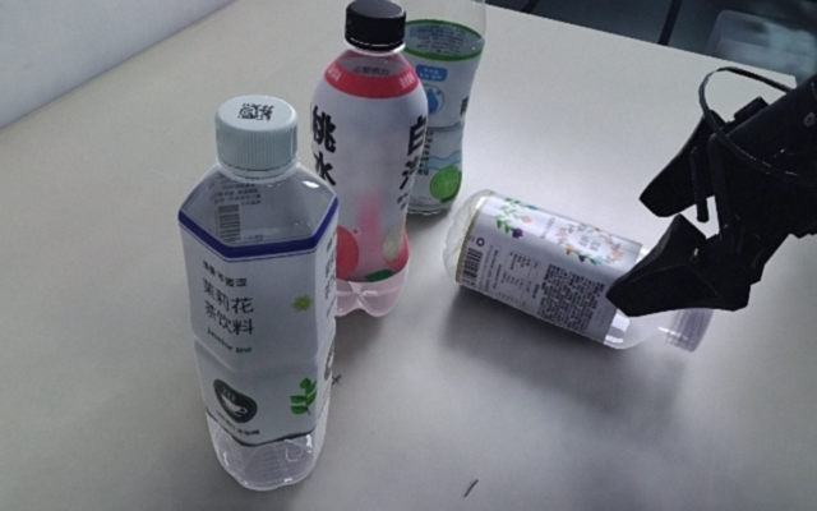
Query: Which is nearer to the camera, would you say: the bottle at (531, 275) or the clear bottle at (241, 254)?
Result: The clear bottle
Query: Do you know how wide the clear bottle at (241, 254) is?
Result: Approx. 6.3 centimeters
